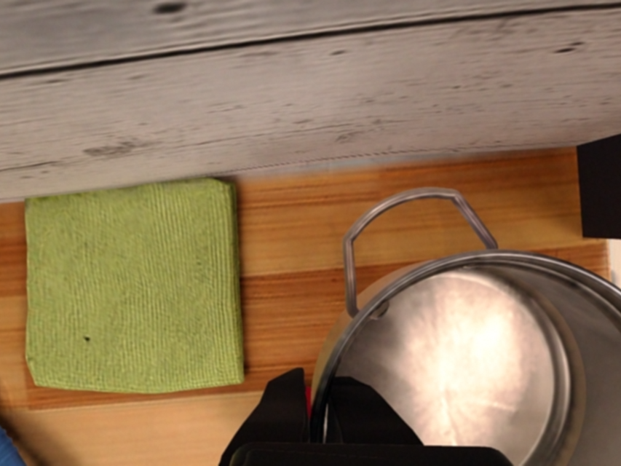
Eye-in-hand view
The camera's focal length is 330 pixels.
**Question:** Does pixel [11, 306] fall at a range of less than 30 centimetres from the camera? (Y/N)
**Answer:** Y

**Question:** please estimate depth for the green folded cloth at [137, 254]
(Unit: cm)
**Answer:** 15.8 centimetres

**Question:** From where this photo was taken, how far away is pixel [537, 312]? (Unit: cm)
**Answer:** 11.4 centimetres

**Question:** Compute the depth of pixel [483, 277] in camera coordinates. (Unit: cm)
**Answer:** 11.2 centimetres

